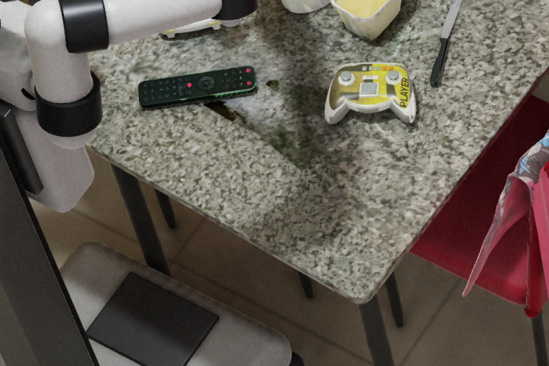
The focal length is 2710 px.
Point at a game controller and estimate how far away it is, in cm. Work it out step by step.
Location: (346, 92)
Edges: (327, 93), (413, 92)
Size in the image = √((413 − 327)² + (93 − 92)²) = 86 px
Physical size ≈ 14.0 cm
Depth = focal length × physical size ÷ size in the image = 2710 × 14.0 ÷ 86 = 441.2 cm
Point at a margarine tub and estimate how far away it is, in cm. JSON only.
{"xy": [367, 12], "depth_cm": 447.9}
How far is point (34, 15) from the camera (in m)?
3.840
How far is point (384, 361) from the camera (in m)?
4.646
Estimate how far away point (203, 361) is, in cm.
481.6
